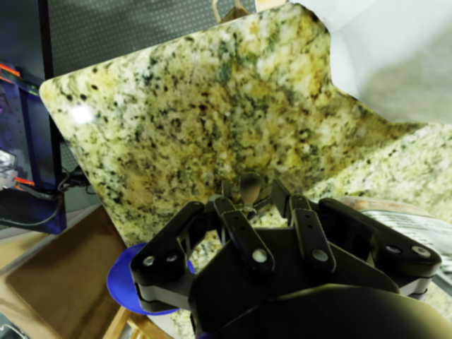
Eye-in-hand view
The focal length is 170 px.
[INFO] the spot at pixel column 326, row 196 L-R distance from jaws (inches): right 4
[INFO] finger-to-spot at pixel column 281, row 167 gap (inches): 2
[INFO] Image up/down needed from the tool axis for the spot at pixel column 279, row 100: up
[INFO] the spot at pixel column 279, row 100 lateral side vs the fingertips: right
[INFO] forward end effector travel left to the spot at pixel column 326, row 196 (inches): 1
[INFO] gripper advance to level with the spot at pixel column 279, row 100 (inches): 1
[INFO] Vertical direction from the tool axis to the spot at pixel column 326, row 196 in wrist view: down
